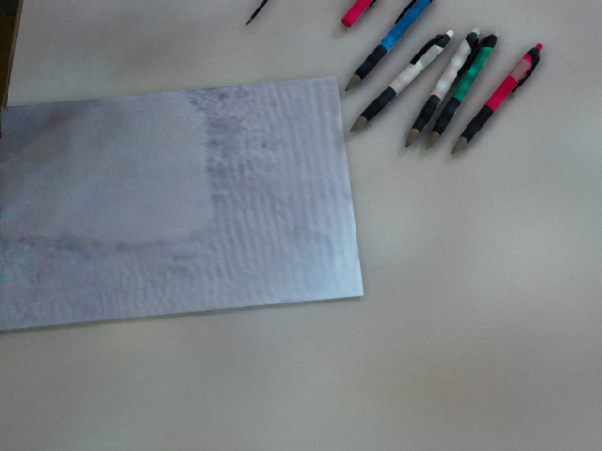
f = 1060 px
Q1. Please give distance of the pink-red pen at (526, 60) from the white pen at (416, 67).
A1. 3.8 inches.

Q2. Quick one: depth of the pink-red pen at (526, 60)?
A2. 36.7 inches.

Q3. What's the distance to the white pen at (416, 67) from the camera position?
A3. 36.7 inches.

